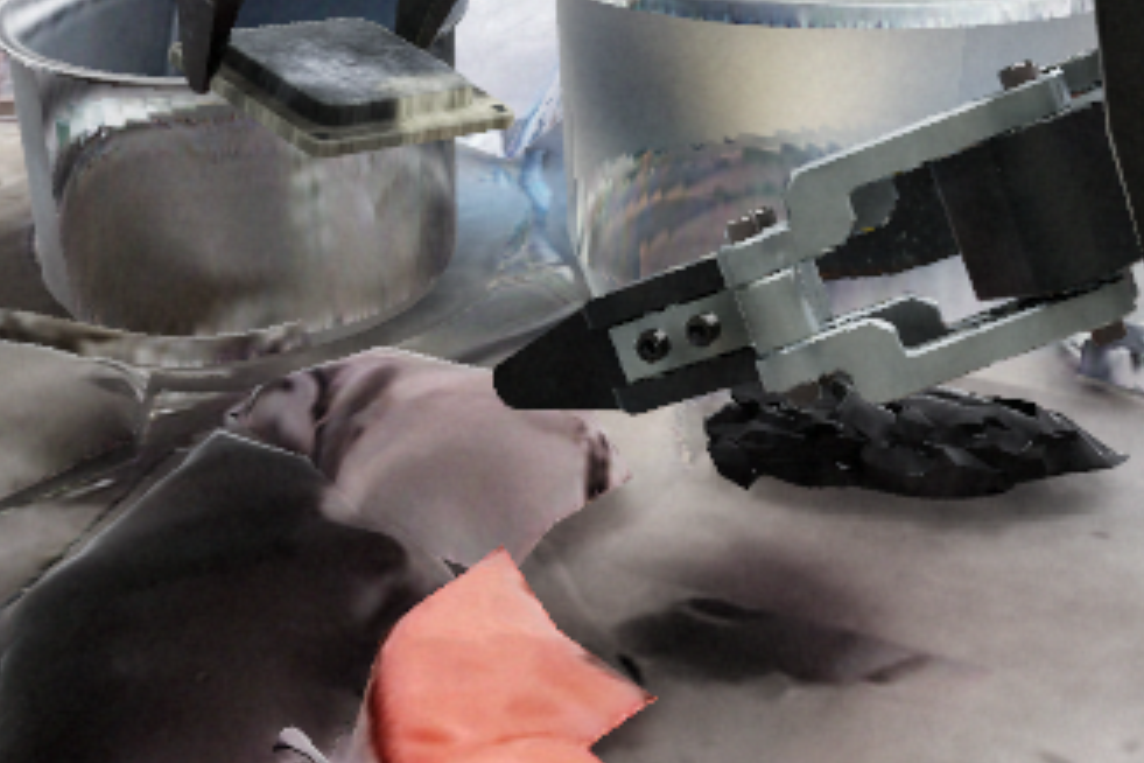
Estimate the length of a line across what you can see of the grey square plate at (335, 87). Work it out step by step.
Actual size ≈ 6.1 cm
Endpoints: (224, 99), (465, 74)
Apparent size = √((465 - 224)² + (99 - 74)²) = 242 px
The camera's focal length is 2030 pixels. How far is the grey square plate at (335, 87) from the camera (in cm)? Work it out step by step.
Distance = focal length × actual size / apparent size = 2030 × 6.1 / 242 = 51.2 cm
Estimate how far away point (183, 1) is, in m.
0.49
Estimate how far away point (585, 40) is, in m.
0.70
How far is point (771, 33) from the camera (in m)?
0.65
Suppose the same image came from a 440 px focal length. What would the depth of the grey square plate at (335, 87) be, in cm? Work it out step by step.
Distance = focal length × actual size / apparent size = 440 × 6.1 / 242 = 11.1 cm
